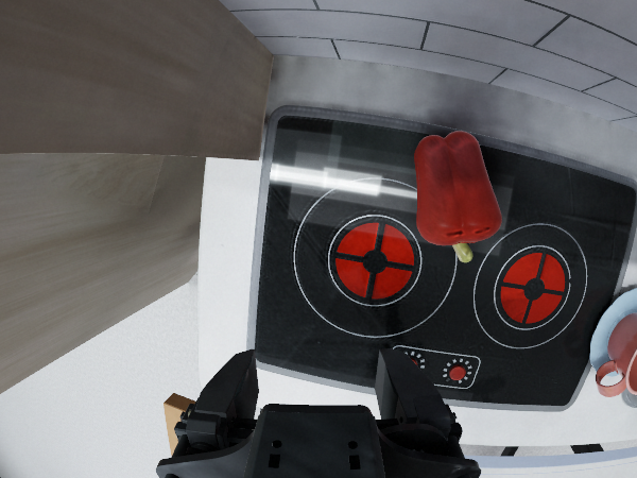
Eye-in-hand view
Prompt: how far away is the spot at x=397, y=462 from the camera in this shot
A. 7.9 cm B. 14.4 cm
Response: A

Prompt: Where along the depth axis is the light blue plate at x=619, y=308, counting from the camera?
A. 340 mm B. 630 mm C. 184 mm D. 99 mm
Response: C

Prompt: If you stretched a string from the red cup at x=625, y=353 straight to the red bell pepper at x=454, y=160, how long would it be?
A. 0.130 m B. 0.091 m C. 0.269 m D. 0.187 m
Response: D

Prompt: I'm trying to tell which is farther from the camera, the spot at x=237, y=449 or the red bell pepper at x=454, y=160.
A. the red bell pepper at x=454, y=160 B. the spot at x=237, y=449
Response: A

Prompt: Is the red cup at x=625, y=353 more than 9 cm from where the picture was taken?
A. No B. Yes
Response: B

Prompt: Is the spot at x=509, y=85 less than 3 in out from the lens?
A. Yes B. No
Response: B

